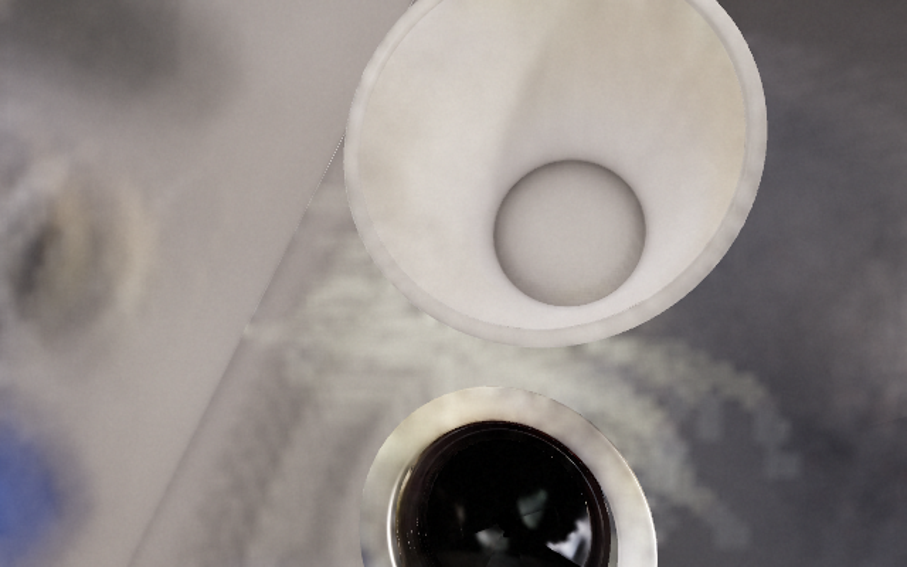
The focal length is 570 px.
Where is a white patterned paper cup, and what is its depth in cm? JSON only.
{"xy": [544, 152], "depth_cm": 21.8}
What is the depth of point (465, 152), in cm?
18.5
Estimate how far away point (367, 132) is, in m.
0.135
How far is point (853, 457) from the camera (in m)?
0.199
